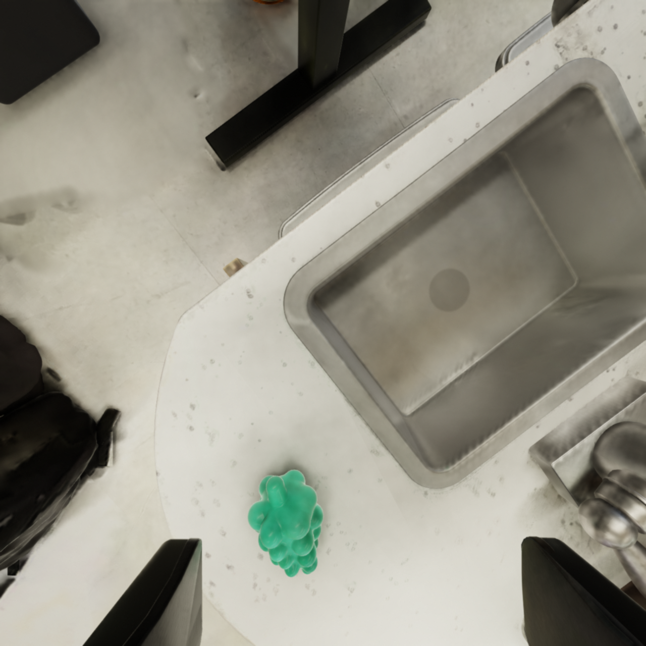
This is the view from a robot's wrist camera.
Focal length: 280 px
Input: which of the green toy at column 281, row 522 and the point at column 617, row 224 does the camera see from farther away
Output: point at column 617, row 224
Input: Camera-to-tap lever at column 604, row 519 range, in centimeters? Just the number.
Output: 16.3
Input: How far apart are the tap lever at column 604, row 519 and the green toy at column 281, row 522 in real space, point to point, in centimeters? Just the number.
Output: 18.5
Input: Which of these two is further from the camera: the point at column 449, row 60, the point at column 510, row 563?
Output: point at column 449, row 60
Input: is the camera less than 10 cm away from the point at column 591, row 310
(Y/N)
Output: N
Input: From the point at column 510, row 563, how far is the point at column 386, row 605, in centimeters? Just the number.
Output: 10.1
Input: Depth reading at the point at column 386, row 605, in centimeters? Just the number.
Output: 21.3
